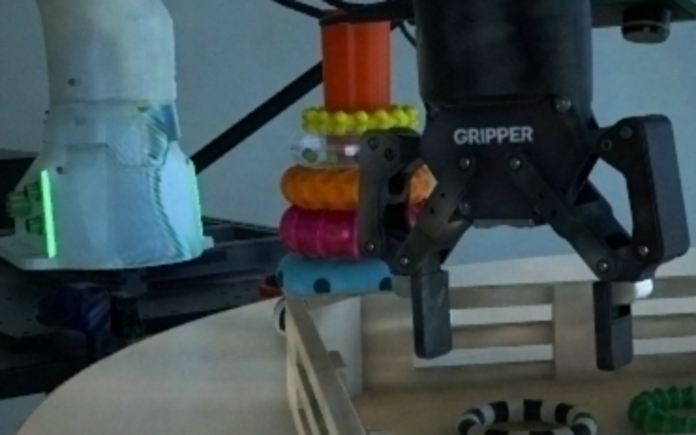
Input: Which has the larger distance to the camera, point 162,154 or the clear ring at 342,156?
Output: point 162,154
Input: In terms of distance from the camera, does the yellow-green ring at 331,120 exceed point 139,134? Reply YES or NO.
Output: NO
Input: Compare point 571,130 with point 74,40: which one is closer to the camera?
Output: point 571,130
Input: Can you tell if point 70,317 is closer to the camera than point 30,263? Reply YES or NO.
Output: YES
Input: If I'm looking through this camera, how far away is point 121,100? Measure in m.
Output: 1.23
